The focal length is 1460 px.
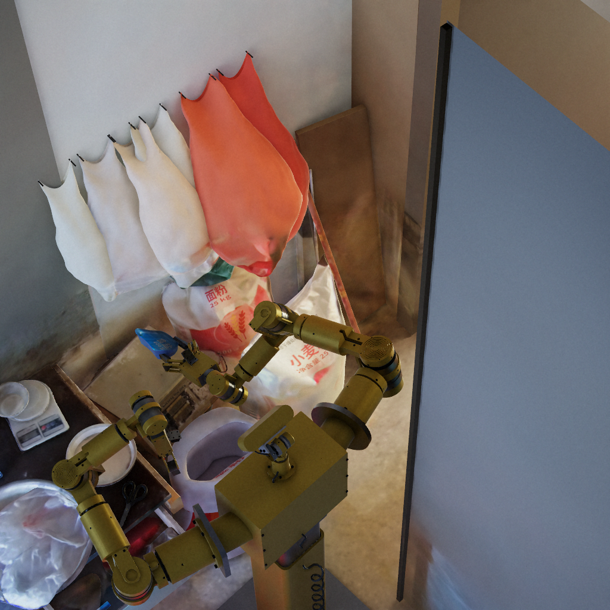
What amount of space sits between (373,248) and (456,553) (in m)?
1.35

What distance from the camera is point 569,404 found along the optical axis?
299.6 cm

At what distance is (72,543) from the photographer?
402.2 centimetres

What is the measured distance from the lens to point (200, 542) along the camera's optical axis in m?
3.64

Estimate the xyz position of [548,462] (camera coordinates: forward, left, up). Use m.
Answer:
(3.233, -0.540, -0.349)

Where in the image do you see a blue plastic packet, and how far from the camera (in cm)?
(169, 347), 446.5 cm

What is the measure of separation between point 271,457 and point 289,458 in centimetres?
13.4

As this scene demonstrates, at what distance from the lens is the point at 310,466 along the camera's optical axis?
369.5 centimetres

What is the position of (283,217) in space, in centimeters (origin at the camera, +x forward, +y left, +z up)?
(418.0, 6.1, 25.0)

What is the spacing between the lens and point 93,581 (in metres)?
4.18

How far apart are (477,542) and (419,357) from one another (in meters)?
0.69

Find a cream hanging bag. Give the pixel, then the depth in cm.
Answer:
(177, 228), 407.2 cm

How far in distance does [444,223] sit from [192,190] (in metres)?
1.26

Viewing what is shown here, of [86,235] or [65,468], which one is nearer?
[65,468]

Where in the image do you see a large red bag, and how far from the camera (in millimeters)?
[257,211], 4123 millimeters

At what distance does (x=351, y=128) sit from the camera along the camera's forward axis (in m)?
4.61

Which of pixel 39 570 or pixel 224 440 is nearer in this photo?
pixel 39 570

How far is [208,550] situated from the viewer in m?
3.64

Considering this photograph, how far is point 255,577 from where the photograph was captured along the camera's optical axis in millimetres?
4226

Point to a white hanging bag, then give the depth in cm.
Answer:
(174, 144), 404.8 cm
